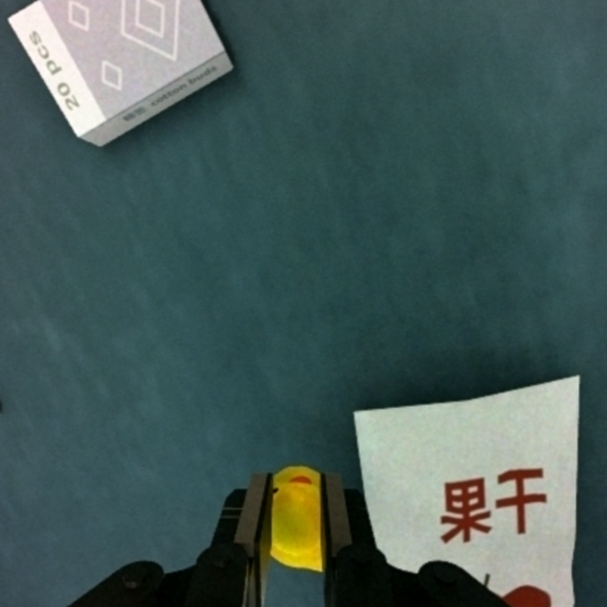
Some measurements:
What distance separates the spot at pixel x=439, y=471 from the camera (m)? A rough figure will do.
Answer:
0.21 m
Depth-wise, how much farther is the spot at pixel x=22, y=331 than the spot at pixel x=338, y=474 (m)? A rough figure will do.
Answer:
0.09 m
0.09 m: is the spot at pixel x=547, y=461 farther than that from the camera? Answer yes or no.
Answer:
Yes
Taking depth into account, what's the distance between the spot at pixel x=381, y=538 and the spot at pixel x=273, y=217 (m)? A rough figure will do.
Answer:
0.17 m
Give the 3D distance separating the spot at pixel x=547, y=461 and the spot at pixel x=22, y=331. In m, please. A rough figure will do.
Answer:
0.27 m
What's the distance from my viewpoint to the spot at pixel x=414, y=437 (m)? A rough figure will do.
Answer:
0.21 m
